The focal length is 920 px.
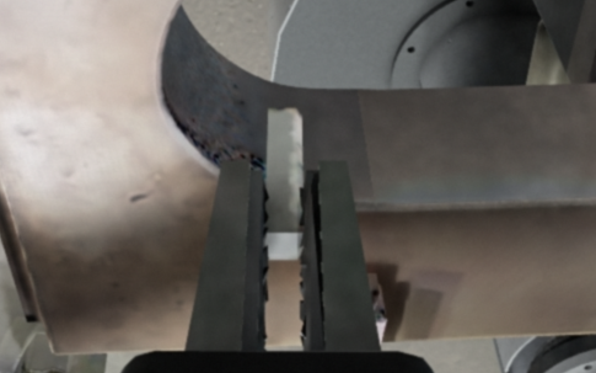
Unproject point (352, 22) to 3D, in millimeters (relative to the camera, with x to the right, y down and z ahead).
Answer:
(62, -187, 1046)

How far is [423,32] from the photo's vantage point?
41.29 inches

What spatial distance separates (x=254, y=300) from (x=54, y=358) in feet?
6.242

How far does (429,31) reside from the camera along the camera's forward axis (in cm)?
104.8

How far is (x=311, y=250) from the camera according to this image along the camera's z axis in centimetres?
13.0

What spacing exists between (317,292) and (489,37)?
3.042ft

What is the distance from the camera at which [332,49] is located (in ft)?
3.515

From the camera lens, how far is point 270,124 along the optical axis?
16.0cm

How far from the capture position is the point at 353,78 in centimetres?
110.3

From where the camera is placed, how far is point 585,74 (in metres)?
0.354

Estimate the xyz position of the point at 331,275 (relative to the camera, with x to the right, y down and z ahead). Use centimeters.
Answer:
(0.5, 1.2, 12.6)

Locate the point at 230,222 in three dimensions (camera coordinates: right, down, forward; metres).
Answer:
(-0.010, 0.005, 0.134)

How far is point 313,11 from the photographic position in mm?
1033

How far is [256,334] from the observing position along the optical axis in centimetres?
12.0
